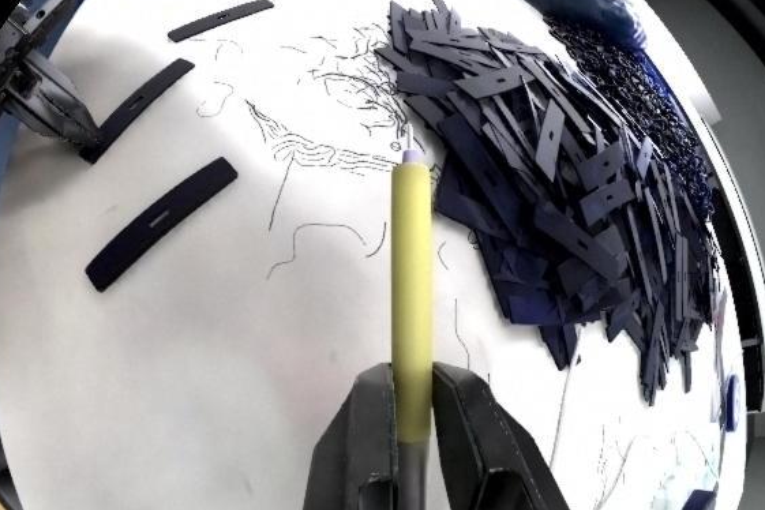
Looking at this frame, how far are the fingertips from the dark grey strip located at 486,90?
Answer: 21.0 cm from the fingertips.
